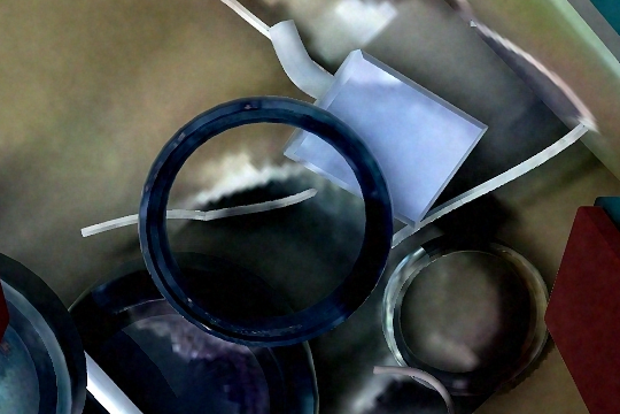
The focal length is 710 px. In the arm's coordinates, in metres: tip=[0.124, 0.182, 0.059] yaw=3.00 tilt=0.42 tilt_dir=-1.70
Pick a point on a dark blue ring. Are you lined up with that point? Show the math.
Dark blue ring: pixel (235, 322)
Where the gripper would land: (268, 181)
Error right in the picture ≈ -0.009 m
Error up in the picture ≈ -0.033 m
Picture right, in the arm's axes = (cos(yaw), sin(yaw)) = (cos(3.00), sin(3.00)) = (-0.990, 0.141)
Picture up, in the arm's axes = (-sin(yaw), cos(yaw)) = (-0.141, -0.990)
Move = error right * picture right + error up * picture up = -0.009 * (-0.990, 0.141) + (-0.033) * (-0.141, -0.990) = (0.014, 0.031) m
Goal = tip + move = (0.124, 0.182) + (0.014, 0.031) = (0.138, 0.213) m
Length of the move = sqrt(0.014^2 + 0.031^2) = 0.034 m
Lined up (within 0.02 m)? 0.034 >= 0.02, so no
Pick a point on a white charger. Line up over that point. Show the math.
White charger: pixel (415, 156)
Where the gripper would land: (268, 181)
Error right in the picture ≈ 0.036 m
Error up in the picture ≈ 0.009 m
Picture right, in the arm's axes = (cos(yaw), sin(yaw)) = (cos(3.00), sin(3.00)) = (-0.990, 0.141)
Picture up, in the arm's axes = (-sin(yaw), cos(yaw)) = (-0.141, -0.990)
Move = error right * picture right + error up * picture up = 0.036 * (-0.990, 0.141) + 0.009 * (-0.141, -0.990) = (-0.037, -0.004) m
Goal = tip + move = (0.124, 0.182) + (-0.037, -0.004) = (0.087, 0.178) m
Length of the move = sqrt((-0.037)^2 + (-0.004)^2) = 0.037 m
Already lined up (within 0.02 m)? 0.037 >= 0.02, so no
